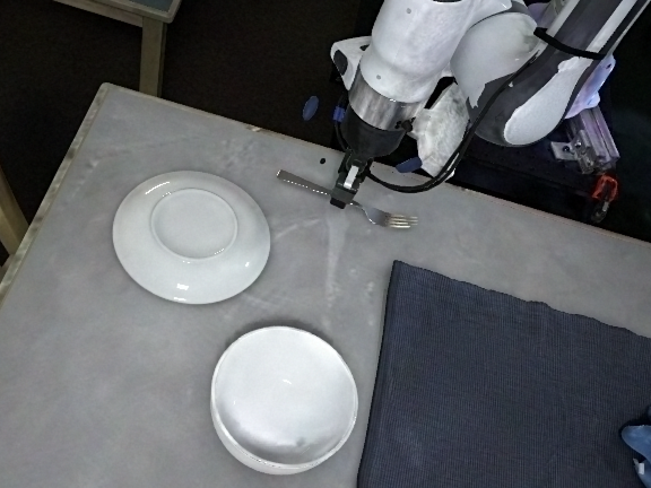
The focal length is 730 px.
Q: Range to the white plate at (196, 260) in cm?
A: 86.2 centimeters.
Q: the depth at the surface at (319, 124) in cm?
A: 211.2 centimeters.
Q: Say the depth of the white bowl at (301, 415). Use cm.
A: 81.1 centimeters.
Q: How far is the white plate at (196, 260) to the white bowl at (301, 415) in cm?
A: 21.9 centimeters.
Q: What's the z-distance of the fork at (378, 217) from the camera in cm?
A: 99.7 centimeters.
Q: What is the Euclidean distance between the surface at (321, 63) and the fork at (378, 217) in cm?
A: 136.1 centimeters.
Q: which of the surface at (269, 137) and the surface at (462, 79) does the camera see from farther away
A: The surface at (269, 137).
